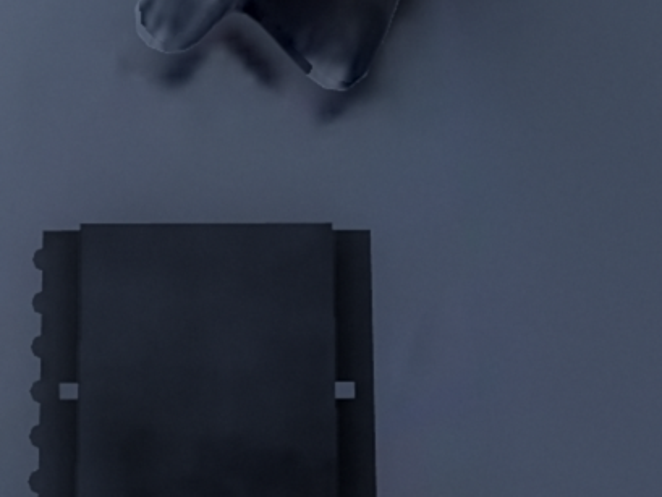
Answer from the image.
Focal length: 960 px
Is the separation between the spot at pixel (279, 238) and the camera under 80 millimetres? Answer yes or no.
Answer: no
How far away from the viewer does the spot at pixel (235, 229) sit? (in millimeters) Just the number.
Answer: 189
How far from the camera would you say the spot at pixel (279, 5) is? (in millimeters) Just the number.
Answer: 195
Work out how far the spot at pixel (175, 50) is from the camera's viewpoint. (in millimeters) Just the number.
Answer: 196
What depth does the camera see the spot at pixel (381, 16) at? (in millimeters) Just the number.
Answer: 196
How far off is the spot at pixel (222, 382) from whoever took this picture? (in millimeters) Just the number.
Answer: 185
